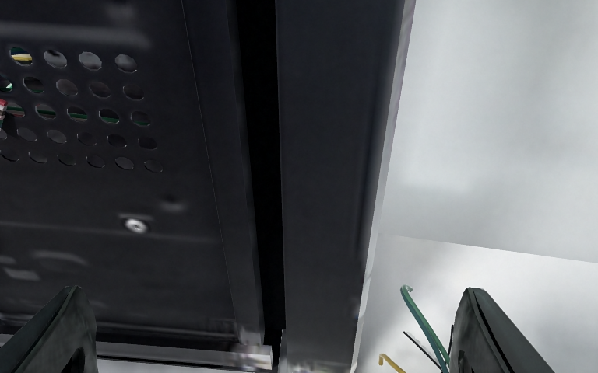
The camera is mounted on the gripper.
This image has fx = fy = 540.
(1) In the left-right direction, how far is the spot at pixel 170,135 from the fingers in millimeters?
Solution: 26 mm left
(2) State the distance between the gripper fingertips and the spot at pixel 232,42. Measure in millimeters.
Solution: 57 mm
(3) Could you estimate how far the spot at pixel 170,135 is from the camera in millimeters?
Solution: 136 mm
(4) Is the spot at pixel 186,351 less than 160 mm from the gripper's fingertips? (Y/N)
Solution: Y
